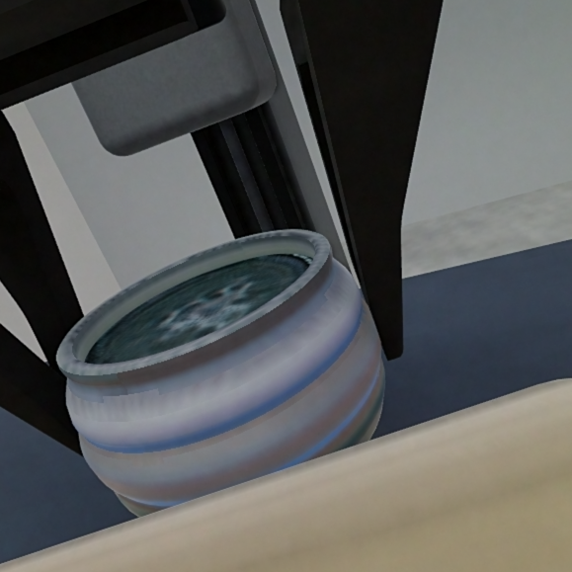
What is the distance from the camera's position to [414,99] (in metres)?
0.068

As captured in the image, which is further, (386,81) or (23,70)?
(23,70)

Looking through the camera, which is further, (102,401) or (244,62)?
(244,62)

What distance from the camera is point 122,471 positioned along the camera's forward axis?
8.7cm

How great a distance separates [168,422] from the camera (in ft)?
0.264

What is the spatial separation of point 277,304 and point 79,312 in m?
0.062

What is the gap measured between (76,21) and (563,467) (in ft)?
0.261

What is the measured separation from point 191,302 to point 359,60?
6.8cm

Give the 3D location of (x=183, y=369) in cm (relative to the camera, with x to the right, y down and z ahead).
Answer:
(-1.6, 1.3, 8.0)

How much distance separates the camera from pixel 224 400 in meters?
0.080

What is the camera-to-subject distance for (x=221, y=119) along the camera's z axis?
457 millimetres

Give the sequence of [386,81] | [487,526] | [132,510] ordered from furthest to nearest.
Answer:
[132,510]
[386,81]
[487,526]

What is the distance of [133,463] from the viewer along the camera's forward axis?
8.5cm

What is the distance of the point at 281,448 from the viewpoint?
83 millimetres

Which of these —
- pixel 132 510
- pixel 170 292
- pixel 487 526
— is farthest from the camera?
pixel 170 292

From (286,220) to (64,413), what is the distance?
0.501m

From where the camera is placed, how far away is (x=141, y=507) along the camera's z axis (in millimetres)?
92

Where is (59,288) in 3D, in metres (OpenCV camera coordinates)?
(-0.051, 0.001, 0.119)

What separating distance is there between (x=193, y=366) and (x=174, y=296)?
0.152 feet

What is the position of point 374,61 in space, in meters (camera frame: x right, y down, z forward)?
(0.011, -0.028, 0.064)

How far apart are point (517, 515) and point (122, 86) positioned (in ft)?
1.566

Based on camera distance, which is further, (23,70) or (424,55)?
(23,70)

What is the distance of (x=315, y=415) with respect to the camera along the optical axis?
84 millimetres
